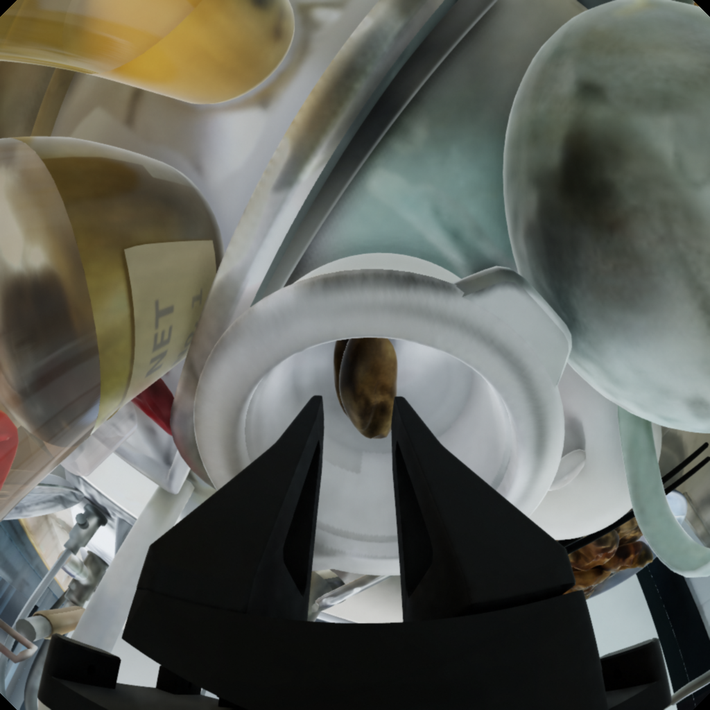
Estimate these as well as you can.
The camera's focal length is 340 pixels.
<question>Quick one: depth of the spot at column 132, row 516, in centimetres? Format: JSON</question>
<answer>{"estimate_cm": 27.3}</answer>
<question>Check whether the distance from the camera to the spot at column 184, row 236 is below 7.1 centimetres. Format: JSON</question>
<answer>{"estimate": false}</answer>
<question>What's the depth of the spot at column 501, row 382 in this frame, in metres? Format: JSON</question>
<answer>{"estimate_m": 0.076}</answer>
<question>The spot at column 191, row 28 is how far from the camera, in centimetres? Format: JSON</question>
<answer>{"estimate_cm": 4.9}</answer>
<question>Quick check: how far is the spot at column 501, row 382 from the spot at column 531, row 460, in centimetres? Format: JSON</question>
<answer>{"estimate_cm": 3.0}</answer>
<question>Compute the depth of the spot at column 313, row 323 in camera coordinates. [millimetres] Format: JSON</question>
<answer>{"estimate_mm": 75}</answer>
